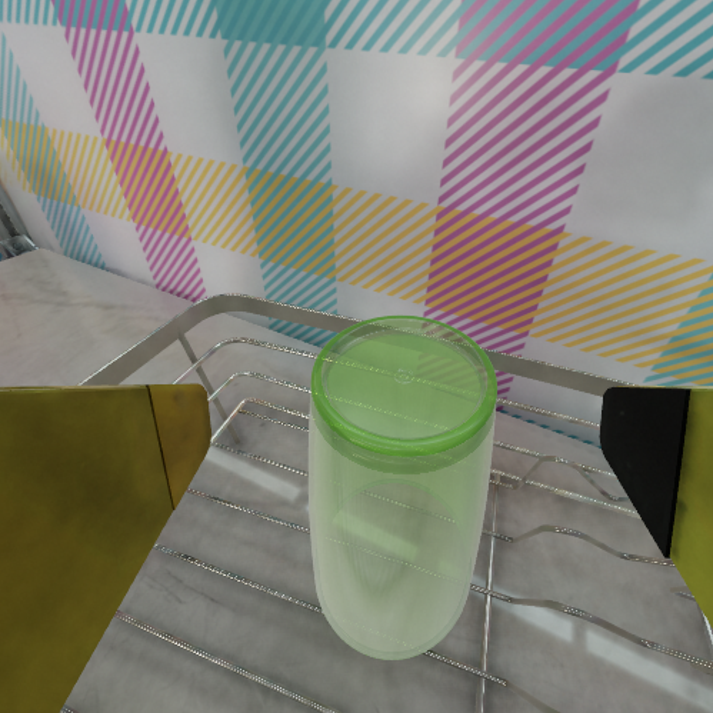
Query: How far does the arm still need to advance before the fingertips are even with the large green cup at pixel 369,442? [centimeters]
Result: That'd be 1.5 cm.
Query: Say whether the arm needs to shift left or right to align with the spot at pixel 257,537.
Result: Going by the photo, left.
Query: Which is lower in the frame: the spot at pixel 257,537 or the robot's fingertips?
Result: The spot at pixel 257,537 is lower in the frame.
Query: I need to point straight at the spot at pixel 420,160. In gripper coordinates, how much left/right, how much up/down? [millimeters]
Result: The alignment correction needed for the spot at pixel 420,160 in the tool frame is 11 mm right and 92 mm up.
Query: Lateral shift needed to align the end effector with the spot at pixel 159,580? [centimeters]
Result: 13.9 cm left, roughly.
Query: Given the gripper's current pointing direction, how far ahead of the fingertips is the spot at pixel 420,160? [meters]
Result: Roughly 0.192 m ahead of the tips.
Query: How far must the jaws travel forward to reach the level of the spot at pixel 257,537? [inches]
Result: Looks like 4.9 in.
